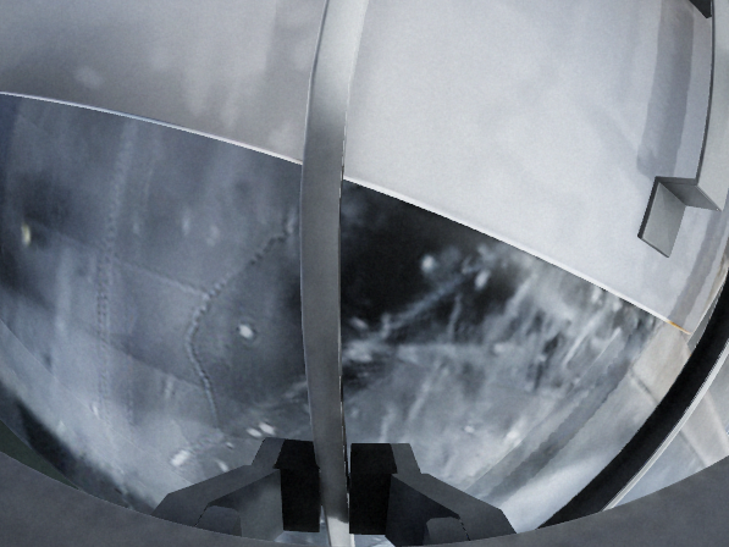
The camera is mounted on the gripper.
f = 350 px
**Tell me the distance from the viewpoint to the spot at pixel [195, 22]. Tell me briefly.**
Its depth is about 62 millimeters.

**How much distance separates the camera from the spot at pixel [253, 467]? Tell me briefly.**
It's roughly 62 millimeters from the lens.

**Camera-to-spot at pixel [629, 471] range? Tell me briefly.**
Somewhere near 79 millimeters.

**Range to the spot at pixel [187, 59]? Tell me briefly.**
Maybe 64 millimeters.

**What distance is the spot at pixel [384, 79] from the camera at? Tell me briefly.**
It's roughly 67 millimeters from the lens.

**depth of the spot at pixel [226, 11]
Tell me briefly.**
62 millimeters or so.

